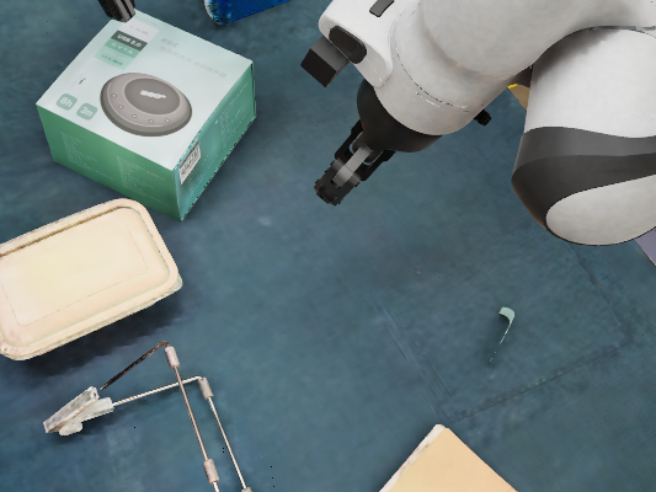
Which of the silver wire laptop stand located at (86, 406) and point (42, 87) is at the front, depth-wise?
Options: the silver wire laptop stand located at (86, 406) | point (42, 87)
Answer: the silver wire laptop stand located at (86, 406)
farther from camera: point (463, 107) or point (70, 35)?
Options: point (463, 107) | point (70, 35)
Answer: point (70, 35)
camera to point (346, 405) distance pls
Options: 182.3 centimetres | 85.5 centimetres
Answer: 85.5 centimetres
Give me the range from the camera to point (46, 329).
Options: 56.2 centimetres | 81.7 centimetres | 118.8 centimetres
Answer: 81.7 centimetres
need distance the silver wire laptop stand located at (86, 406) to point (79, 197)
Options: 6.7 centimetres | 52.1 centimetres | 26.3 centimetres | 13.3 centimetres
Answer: 26.3 centimetres
